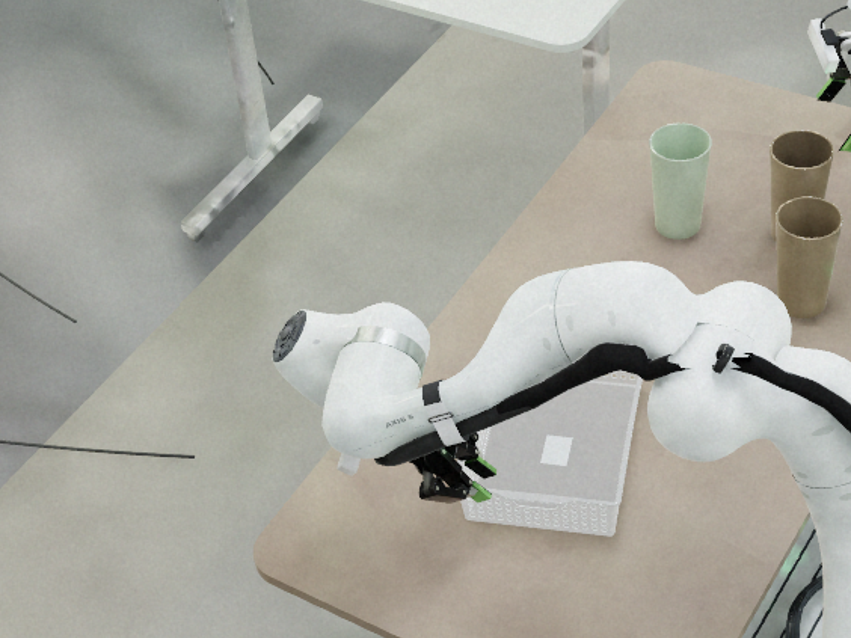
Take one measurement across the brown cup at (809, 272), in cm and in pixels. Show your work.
True span ≈ 17.3 cm
Endpoints: (809, 196), (809, 317)
Apparent span = 317 - 196 = 121 px
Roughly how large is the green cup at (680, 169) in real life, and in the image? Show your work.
True span ≈ 17.2 cm
Endpoints: (680, 124), (680, 239)
Apparent span = 239 - 124 = 115 px
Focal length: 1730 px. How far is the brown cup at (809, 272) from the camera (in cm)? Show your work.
Depth = focal length · true span / apparent span = 1730 · 17.3 / 121 = 247.3 cm
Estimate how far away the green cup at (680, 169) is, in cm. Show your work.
Depth = focal length · true span / apparent span = 1730 · 17.2 / 115 = 258.7 cm
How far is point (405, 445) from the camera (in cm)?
187.6
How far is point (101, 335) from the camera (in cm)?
387.4
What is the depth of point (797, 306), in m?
2.392
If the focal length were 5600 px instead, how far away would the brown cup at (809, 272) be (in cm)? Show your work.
Depth = focal length · true span / apparent span = 5600 · 17.3 / 121 = 800.7 cm
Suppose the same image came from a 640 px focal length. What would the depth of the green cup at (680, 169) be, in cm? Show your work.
Depth = focal length · true span / apparent span = 640 · 17.2 / 115 = 95.7 cm
